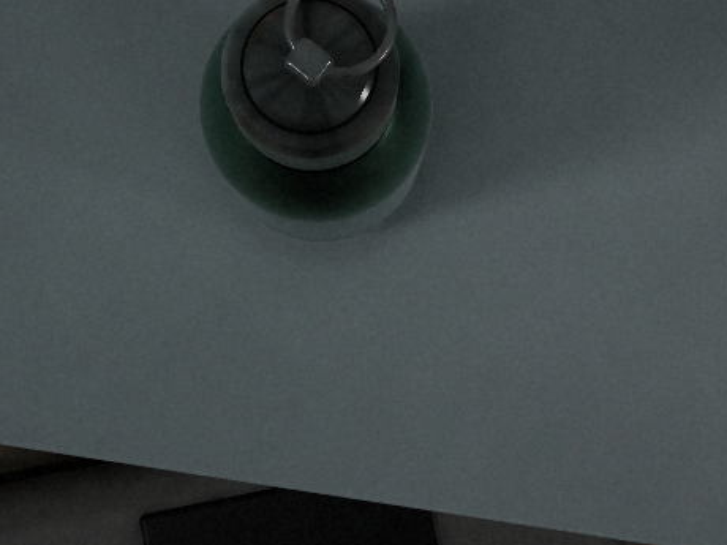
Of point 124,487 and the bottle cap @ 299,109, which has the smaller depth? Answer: bottle cap @ 299,109
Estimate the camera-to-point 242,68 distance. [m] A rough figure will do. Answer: 0.37
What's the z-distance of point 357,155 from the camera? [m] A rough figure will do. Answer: 0.40
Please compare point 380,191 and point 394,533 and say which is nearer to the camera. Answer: point 380,191
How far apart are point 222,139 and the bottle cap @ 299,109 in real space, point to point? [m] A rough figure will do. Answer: 0.05
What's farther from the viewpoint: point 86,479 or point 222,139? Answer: point 86,479
